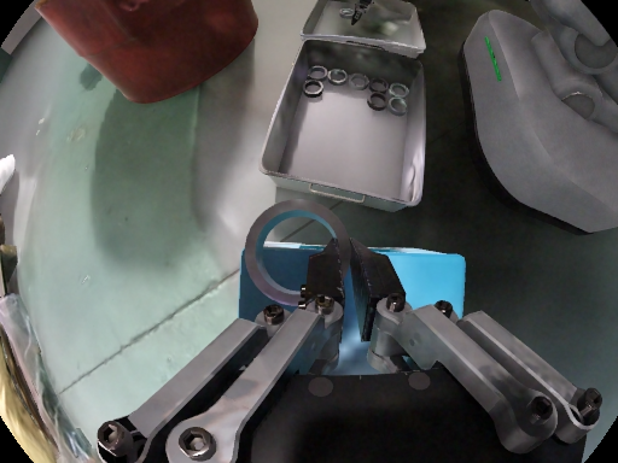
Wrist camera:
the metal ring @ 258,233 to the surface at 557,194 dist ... 0.55 meters
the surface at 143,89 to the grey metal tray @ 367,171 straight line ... 0.69 meters
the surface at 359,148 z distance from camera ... 0.55 meters
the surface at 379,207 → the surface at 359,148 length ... 0.15 meters
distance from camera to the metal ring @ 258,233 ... 0.12 meters
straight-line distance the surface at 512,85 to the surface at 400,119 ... 0.30 meters
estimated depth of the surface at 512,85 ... 0.30 meters
